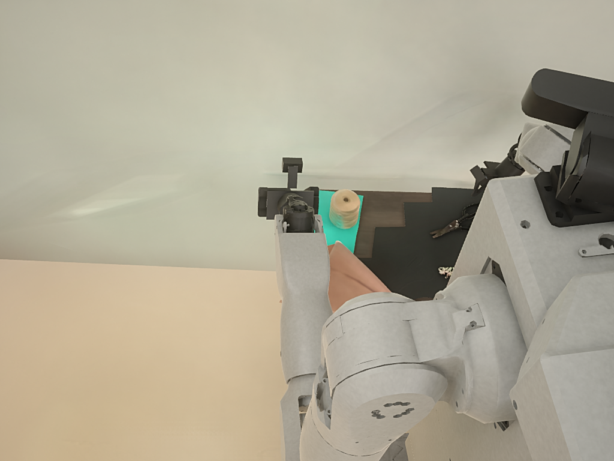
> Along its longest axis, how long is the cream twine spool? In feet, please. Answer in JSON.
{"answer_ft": 0.3}
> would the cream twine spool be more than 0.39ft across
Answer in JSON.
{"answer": false}
